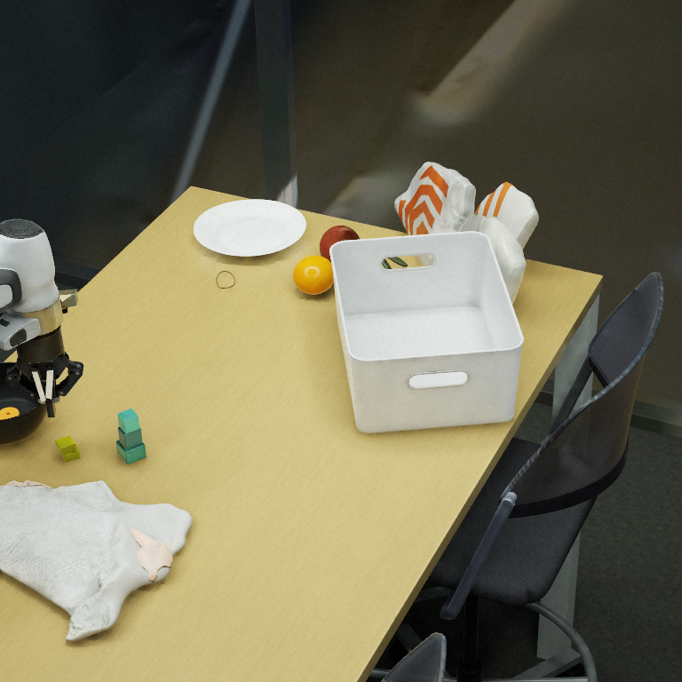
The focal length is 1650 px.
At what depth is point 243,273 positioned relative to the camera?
323.7 cm

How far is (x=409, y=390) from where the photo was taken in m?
2.760

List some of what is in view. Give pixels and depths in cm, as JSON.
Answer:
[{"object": "white plate", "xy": [229, 227], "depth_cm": 337.8}, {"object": "white plastic bin", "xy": [430, 330], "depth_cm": 305.7}, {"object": "orange fruit", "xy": [321, 273], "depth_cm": 312.7}, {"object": "chair", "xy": [549, 513], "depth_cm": 305.3}, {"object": "white towel", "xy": [36, 523], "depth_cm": 257.2}, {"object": "cloth", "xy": [150, 558], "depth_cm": 252.3}]

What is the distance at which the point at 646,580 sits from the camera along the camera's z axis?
3947mm

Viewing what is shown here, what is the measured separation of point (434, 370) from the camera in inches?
107.86

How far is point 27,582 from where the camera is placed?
250.3 cm

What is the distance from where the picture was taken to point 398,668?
2.339 meters

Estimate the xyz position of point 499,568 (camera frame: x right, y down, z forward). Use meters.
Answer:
(0.282, 0.405, 2.935)

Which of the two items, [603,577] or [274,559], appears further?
[603,577]

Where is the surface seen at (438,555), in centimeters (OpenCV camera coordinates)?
(15.2, 33.6, 258.5)

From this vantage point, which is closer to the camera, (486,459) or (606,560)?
(486,459)

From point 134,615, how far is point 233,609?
14.7cm

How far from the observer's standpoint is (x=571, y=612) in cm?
368.2

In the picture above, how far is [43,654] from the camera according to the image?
2.403 meters

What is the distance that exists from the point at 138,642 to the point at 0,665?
0.201 metres

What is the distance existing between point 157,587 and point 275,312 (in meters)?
0.762

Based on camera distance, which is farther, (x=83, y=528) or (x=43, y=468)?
(x=43, y=468)

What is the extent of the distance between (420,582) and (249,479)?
36.3 centimetres
